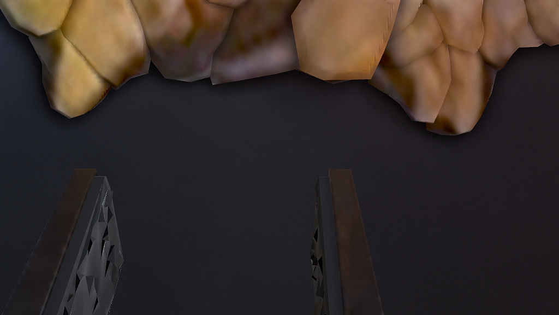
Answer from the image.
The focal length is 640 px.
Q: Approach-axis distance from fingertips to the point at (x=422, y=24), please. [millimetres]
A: 158mm from the fingertips.
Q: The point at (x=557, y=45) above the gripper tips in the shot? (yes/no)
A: Yes.
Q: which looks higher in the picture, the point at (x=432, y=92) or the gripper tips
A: The point at (x=432, y=92) is higher in the picture.
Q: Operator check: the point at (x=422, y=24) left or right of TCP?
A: right
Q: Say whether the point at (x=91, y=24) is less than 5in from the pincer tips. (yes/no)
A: No
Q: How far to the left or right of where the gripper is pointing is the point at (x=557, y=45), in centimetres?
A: Best guess: 12.9cm right.
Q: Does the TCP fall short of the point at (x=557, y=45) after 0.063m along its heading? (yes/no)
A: Yes
